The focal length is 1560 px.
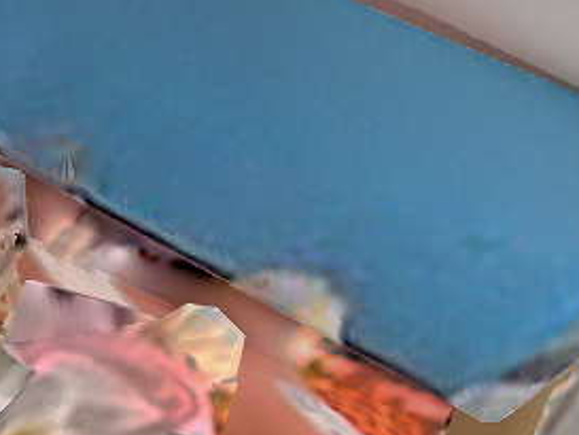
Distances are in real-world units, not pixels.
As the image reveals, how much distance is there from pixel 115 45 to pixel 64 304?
0.119 m

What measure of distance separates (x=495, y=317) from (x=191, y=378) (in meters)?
0.114

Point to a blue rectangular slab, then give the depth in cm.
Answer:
(342, 213), 58.4 cm

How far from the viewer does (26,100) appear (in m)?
0.598

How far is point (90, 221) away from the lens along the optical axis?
582mm

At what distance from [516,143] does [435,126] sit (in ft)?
0.101

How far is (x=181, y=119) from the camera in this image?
23.54 inches

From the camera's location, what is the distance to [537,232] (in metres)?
0.586

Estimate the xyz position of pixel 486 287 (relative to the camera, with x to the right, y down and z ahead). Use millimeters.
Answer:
(71, 26, 574)

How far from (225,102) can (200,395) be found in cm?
12.5

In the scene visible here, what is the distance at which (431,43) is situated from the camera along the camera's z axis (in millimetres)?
621

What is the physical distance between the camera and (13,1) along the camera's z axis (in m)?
0.618

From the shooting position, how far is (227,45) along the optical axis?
0.614 meters

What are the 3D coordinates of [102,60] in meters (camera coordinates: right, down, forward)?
(-0.073, -0.061, 0.608)

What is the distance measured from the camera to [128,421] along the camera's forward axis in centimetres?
53.9
